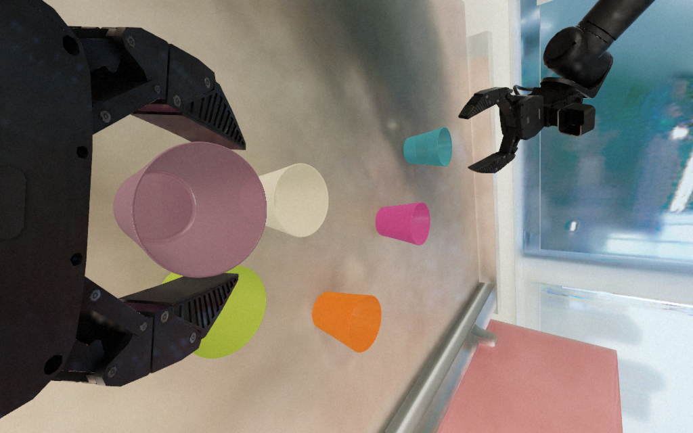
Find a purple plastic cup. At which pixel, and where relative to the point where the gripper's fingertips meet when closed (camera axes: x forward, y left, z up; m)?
(196, 221), offset (0.046, 0.045, -0.008)

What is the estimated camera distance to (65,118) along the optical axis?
0.209 feet

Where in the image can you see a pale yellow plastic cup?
(302, 197)

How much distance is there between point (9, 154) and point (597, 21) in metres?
0.80

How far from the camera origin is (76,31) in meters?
0.09

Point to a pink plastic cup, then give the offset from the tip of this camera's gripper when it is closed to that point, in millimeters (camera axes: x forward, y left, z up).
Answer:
[409, 231], offset (320, -190, -29)

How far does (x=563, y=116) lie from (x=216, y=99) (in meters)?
0.63

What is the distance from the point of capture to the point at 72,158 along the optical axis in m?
0.07

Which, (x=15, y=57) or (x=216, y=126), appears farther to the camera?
(x=216, y=126)

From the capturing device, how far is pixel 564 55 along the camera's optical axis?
58.1 centimetres

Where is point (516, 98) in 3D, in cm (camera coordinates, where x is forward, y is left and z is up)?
(58.9, -33.6, 23.3)

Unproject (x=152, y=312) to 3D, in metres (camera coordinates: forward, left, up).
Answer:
(0.117, 0.076, -0.038)

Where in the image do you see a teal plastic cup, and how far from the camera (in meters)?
[422, 150], 0.617 meters

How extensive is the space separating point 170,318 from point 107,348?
0.083ft

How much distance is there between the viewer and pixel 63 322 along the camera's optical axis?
66mm

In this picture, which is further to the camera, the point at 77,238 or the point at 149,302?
the point at 149,302

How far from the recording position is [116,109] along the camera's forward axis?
3.65 inches

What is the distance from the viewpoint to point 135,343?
107mm

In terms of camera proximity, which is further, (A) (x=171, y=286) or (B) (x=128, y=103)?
(A) (x=171, y=286)

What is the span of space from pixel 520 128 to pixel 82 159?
67.4cm

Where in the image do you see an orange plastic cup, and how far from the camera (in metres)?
[346,321], 0.401 metres

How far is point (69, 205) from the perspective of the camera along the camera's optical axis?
0.07m
